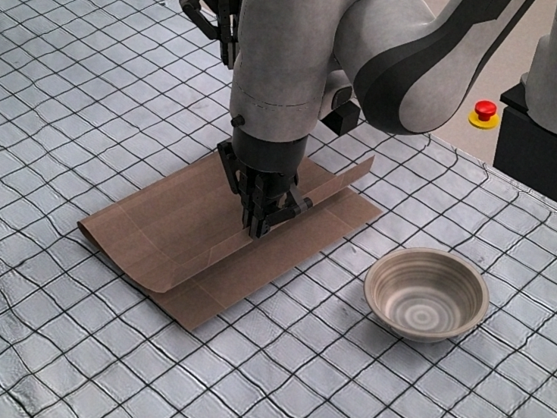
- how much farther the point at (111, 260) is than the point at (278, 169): 6.3 inches
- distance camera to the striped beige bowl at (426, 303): 45.6 inches
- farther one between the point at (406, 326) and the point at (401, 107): the point at (406, 326)
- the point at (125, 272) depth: 46.3 inches
